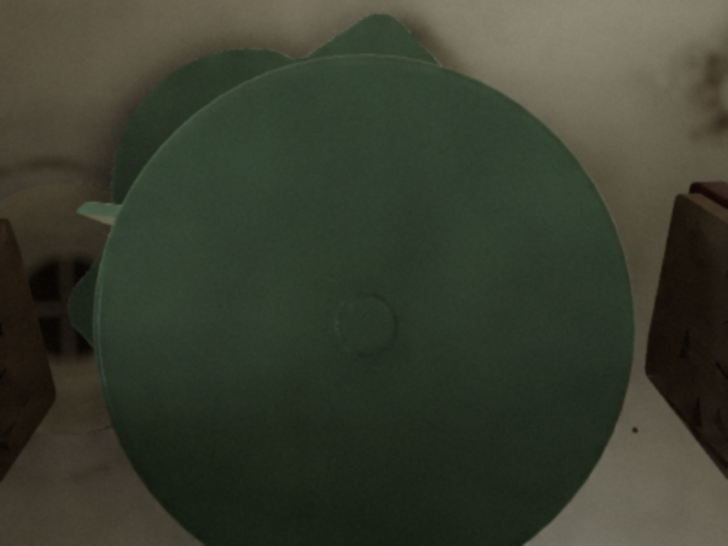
how much farther the point at (528, 47) is than the point at (20, 420)	0.07 meters.
the point at (7, 36) range from camera	0.13 meters.
distance from camera to the point at (496, 51)	0.13 meters.
depth of the point at (711, 158)	0.13 meters.
the point at (496, 51)–the point at (633, 231) distance	0.05 meters.
spatial distance the point at (77, 411) to the point at (528, 47)	0.12 meters.
